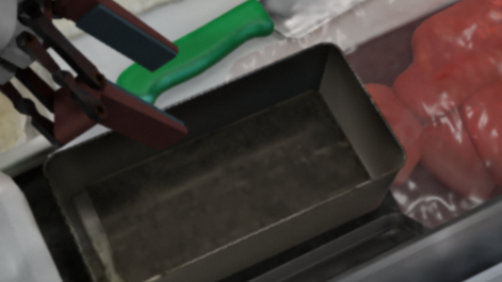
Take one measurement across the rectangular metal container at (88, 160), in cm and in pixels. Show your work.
Real size ≈ 23.6 cm
Edge pixels: (74, 244), (379, 109)
Size in the image = √((379 - 74)² + (244 - 109)²) = 334 px
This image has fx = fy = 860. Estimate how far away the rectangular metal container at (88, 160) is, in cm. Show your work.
Distance from the camera = focal length × real size / size in the image = 860 × 23.6 / 334 = 60.8 cm
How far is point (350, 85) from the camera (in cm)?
59.9
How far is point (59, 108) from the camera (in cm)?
40.8
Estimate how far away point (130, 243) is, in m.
0.610
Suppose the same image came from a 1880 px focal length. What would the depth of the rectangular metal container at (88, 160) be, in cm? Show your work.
Distance from the camera = focal length × real size / size in the image = 1880 × 23.6 / 334 = 132.8 cm
